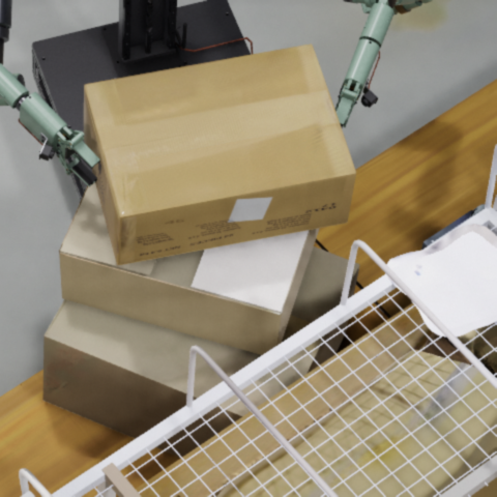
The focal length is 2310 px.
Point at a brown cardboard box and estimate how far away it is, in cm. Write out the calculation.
Pixel: (229, 185)
Edges: (202, 63), (236, 243)
Span in pixels = √((236 - 202)² + (243 - 63)²) = 183 px
True span ≈ 36.1 cm
Distance from the camera = focal length · true span / span in pixels = 2310 · 36.1 / 183 = 455.7 cm
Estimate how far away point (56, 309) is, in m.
5.964
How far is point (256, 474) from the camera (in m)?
4.182
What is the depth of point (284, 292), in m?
4.504
